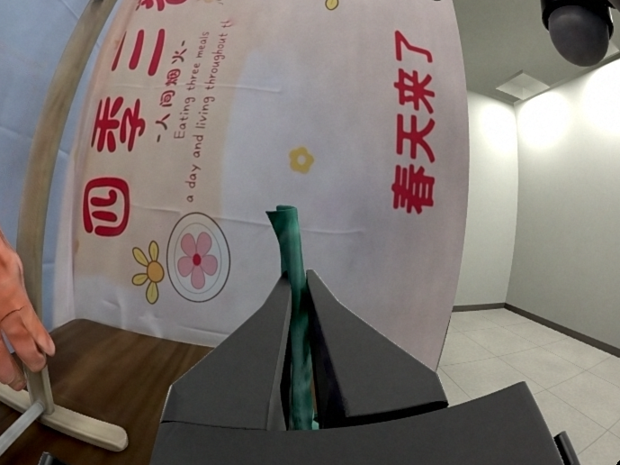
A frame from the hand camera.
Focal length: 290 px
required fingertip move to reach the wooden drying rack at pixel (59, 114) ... 0.20 meters left, 0.07 meters up and 0.11 meters forward
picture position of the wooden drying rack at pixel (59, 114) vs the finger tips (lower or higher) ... higher
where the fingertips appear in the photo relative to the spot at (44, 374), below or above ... above
